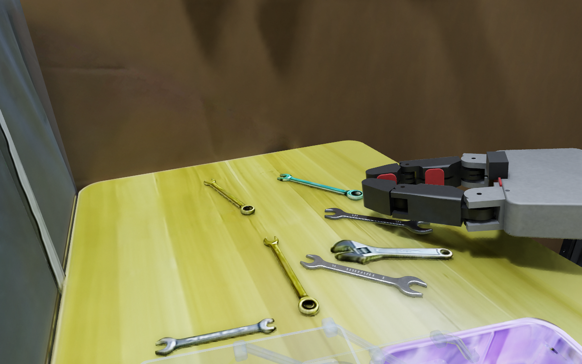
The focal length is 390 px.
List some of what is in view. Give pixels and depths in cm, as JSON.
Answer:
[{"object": "green ratcheting wrench", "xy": [353, 194], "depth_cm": 67.5}, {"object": "dark grey open-end wrench", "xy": [343, 215], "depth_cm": 60.9}, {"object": "gold ratcheting wrench", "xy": [279, 256], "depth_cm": 51.9}, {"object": "small silver open-end wrench", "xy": [170, 344], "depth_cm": 39.4}, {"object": "silver adjustable wrench", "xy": [346, 254], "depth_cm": 51.0}]

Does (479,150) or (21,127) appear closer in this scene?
(21,127)

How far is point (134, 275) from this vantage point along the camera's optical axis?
0.50 m

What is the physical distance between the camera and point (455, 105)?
3.467 ft

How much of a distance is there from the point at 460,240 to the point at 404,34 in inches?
22.08

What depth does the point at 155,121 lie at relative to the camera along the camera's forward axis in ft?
2.55

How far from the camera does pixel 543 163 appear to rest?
0.53m

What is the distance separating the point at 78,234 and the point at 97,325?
215 millimetres

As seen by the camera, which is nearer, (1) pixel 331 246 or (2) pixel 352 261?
(2) pixel 352 261

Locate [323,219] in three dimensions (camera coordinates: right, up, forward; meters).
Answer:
(0.050, -0.058, 0.611)

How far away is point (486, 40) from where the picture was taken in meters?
1.01

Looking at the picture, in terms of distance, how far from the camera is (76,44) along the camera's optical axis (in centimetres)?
67.7

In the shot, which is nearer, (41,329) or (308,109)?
(41,329)

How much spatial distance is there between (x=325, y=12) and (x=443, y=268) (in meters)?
0.58

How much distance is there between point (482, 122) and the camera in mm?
1120

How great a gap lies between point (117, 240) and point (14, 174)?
19.6 centimetres

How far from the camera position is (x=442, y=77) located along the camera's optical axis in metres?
1.00

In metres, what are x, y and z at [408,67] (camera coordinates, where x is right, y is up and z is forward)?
(0.284, 0.276, 0.953)
